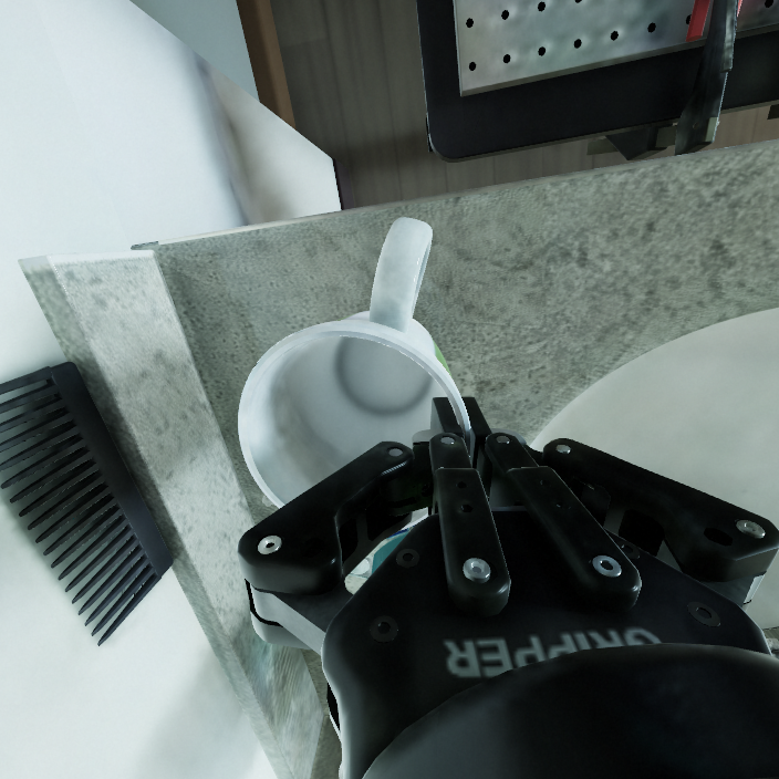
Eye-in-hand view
Question: Lateral offset, tool tip to the black comb near 106,468? I need it in centimetres. Just the number. Positive means right.
Answer: -19.5

Question: Along the approach axis, how far is the black comb near 106,468 ahead of the jaws? I need it in centimetres. Just the number.
Answer: 4.1

